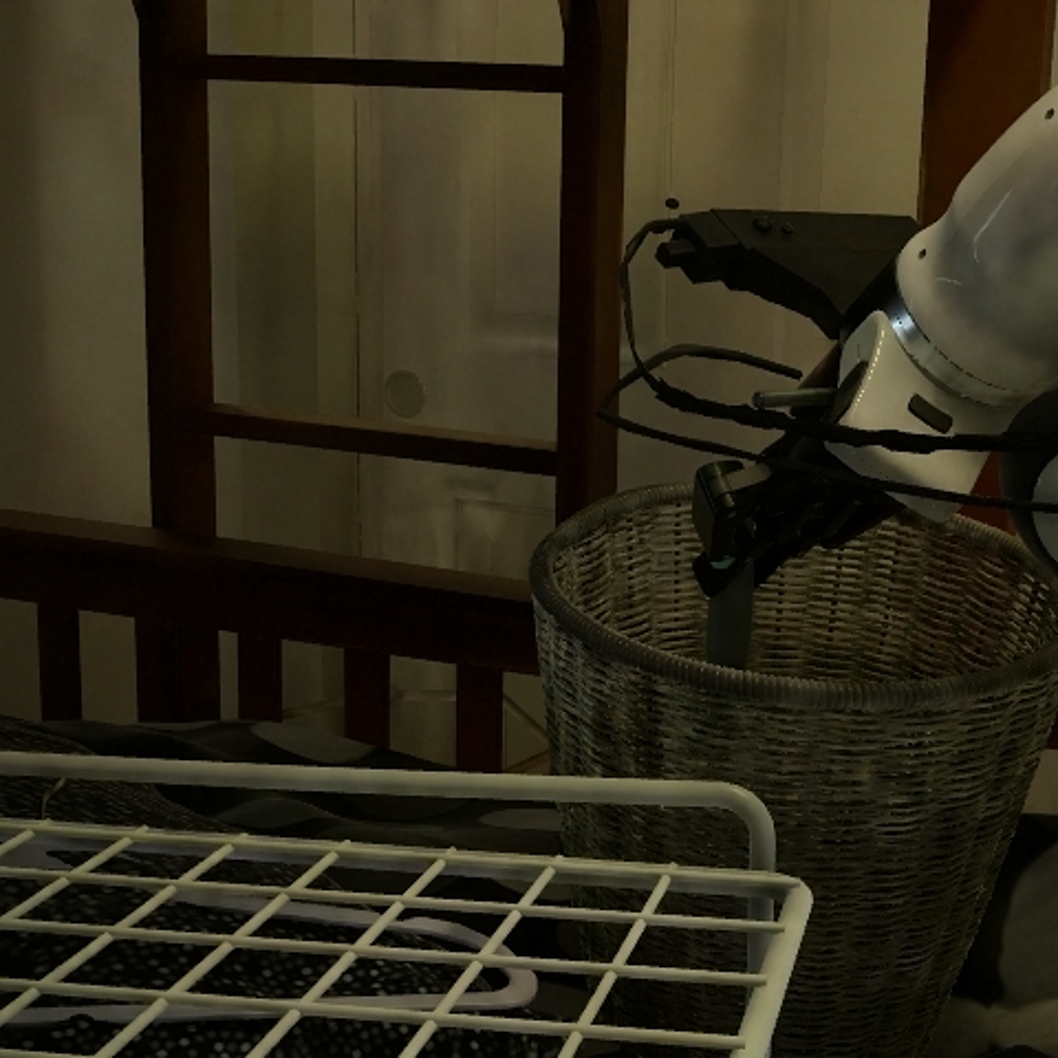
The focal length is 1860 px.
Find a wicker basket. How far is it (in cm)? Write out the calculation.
Position in the image: (929, 926)
Edges: (540, 665), (1011, 839)
Size in pixels = √((1011 - 540)² + (839 - 665)²) = 502 px
True size ≈ 25.1 cm
Distance = focal length · true size / size in pixels = 1860 · 25.1 / 502 = 93.0 cm
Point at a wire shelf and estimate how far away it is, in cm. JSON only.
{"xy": [765, 968], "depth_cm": 35.3}
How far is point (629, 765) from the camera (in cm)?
89.8
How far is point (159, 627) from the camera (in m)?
1.56
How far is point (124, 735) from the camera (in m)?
1.31
